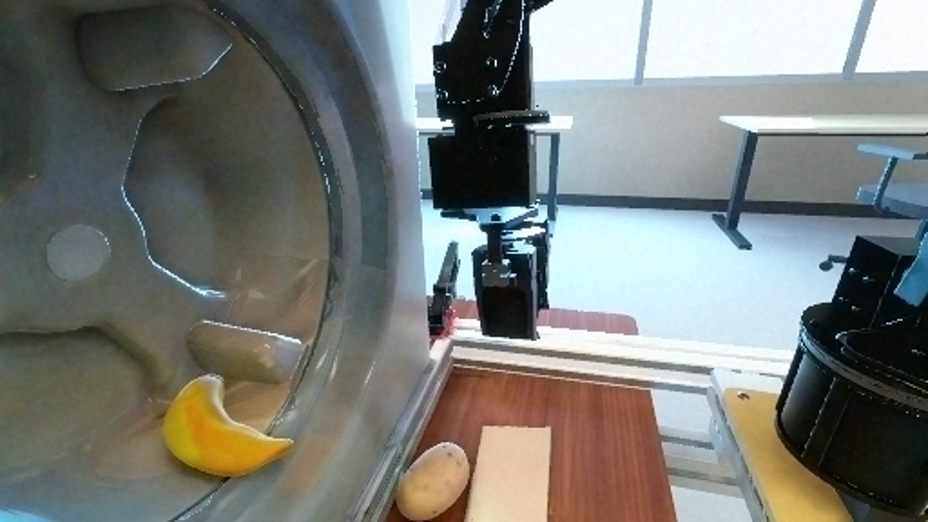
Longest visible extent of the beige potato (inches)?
2.4
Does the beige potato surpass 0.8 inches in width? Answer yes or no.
Yes.
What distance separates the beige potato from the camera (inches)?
12.0
